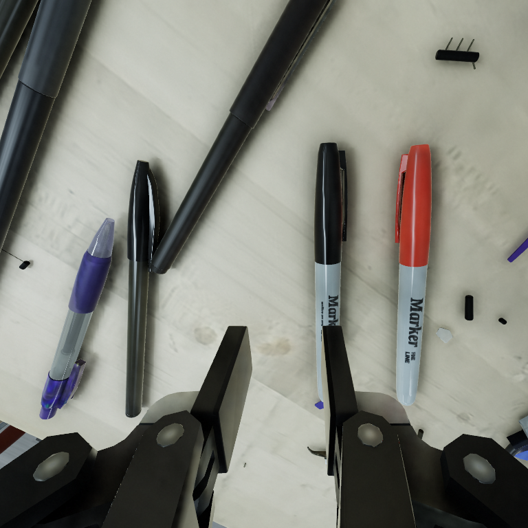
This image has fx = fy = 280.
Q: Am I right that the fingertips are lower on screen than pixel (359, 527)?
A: no
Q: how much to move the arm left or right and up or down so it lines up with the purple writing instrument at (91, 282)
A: left 9.5 centimeters; up 1.1 centimeters
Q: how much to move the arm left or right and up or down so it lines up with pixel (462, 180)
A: right 7.6 centimeters; up 5.7 centimeters
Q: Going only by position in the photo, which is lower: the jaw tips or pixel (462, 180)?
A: the jaw tips
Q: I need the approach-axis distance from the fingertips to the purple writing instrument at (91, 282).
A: 3.5 centimeters
